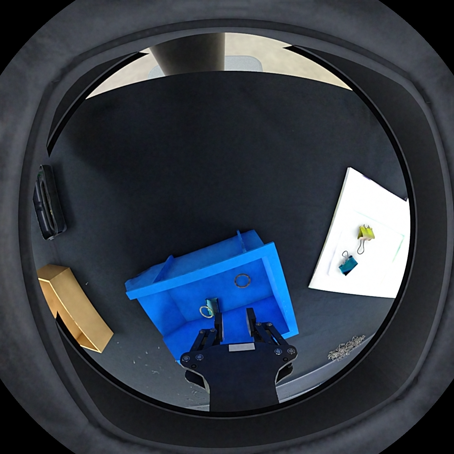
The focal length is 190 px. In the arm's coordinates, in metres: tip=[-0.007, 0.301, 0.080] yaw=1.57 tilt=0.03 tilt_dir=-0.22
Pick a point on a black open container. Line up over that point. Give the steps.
Black open container: pixel (41, 197)
Where the gripper would land: (231, 291)
Gap right in the picture: about -0.293 m
Gap up in the picture: about 0.157 m
Picture right, in the arm's axes = (cos(yaw), sin(yaw)) = (cos(1.57), sin(1.57)) = (0.001, 1.000)
Picture up, in the arm's axes = (-sin(yaw), cos(yaw)) = (-1.000, 0.001)
Move = gap right * picture right + gap up * picture up = -0.293 * (0.001, 1.000) + 0.157 * (-1.000, 0.001) = (-0.157, -0.293) m
Goal = tip + move = (-0.007, 0.301) + (-0.157, -0.293) = (-0.164, 0.008) m
Length of the move = sqrt((-0.157)^2 + (-0.293)^2) = 0.332 m
Lined up already (within 0.02 m)? 0.332 >= 0.02, so no
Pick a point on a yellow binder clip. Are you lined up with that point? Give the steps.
Yellow binder clip: pixel (365, 234)
Where the gripper would land: (231, 291)
Gap right in the picture: about 0.187 m
Gap up in the picture: about 0.068 m
Picture right, in the arm's axes = (cos(yaw), sin(yaw)) = (cos(1.57), sin(1.57)) = (0.001, 1.000)
Picture up, in the arm's axes = (-sin(yaw), cos(yaw)) = (-1.000, 0.001)
Move = gap right * picture right + gap up * picture up = 0.187 * (0.001, 1.000) + 0.068 * (-1.000, 0.001) = (-0.068, 0.187) m
Goal = tip + move = (-0.007, 0.301) + (-0.068, 0.187) = (-0.075, 0.488) m
Length of the move = sqrt((-0.068)^2 + 0.187^2) = 0.199 m
Lined up (within 0.02 m)? 0.199 >= 0.02, so no
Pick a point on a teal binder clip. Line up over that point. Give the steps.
Teal binder clip: pixel (349, 265)
Where the gripper would land: (231, 291)
Gap right in the picture: about 0.168 m
Gap up in the picture: about 0.022 m
Picture right, in the arm's axes = (cos(yaw), sin(yaw)) = (cos(1.57), sin(1.57)) = (0.001, 1.000)
Picture up, in the arm's axes = (-sin(yaw), cos(yaw)) = (-1.000, 0.001)
Move = gap right * picture right + gap up * picture up = 0.168 * (0.001, 1.000) + 0.022 * (-1.000, 0.001) = (-0.022, 0.168) m
Goal = tip + move = (-0.007, 0.301) + (-0.022, 0.168) = (-0.029, 0.469) m
Length of the move = sqrt((-0.022)^2 + 0.168^2) = 0.169 m
Lined up already (within 0.02 m)? 0.169 >= 0.02, so no
